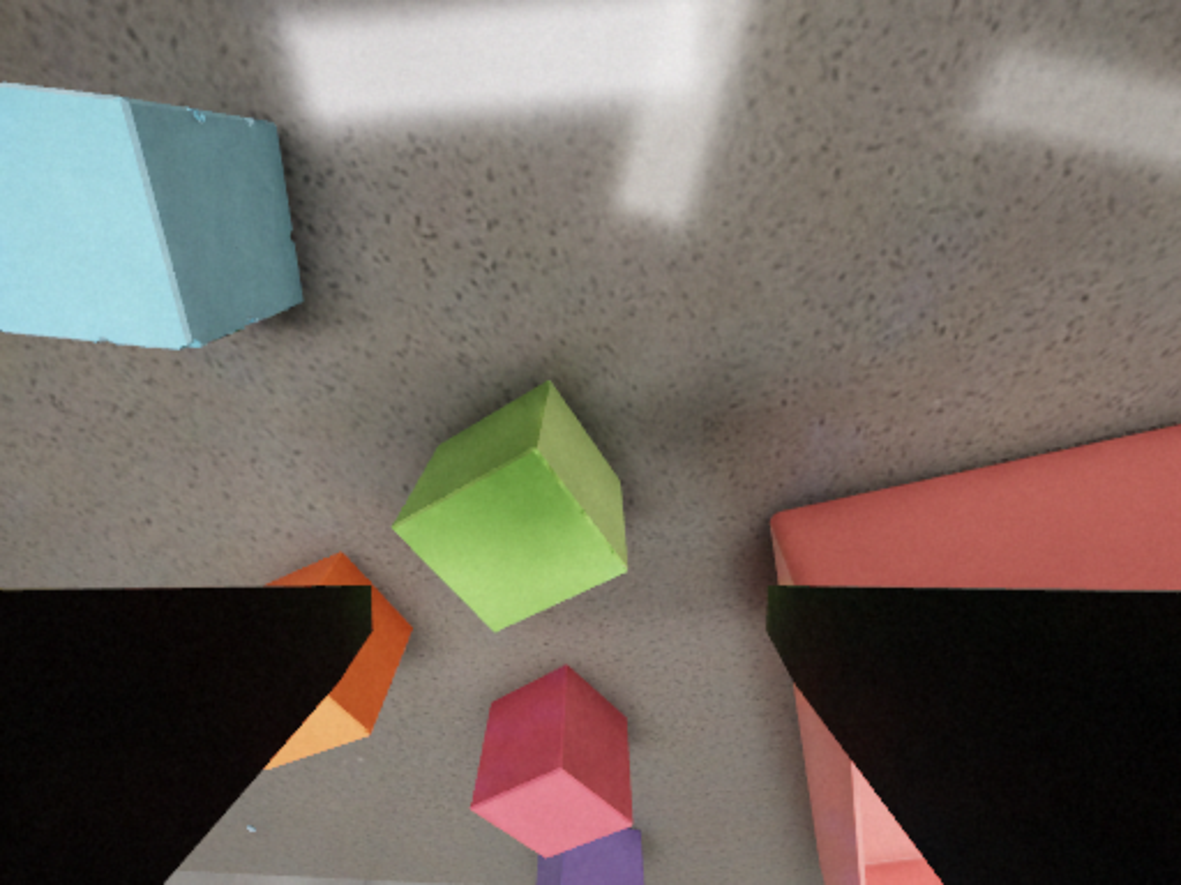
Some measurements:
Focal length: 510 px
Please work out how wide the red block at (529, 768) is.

0.077 meters.

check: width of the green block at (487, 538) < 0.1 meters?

Yep.

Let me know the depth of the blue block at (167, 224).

0.120 meters.

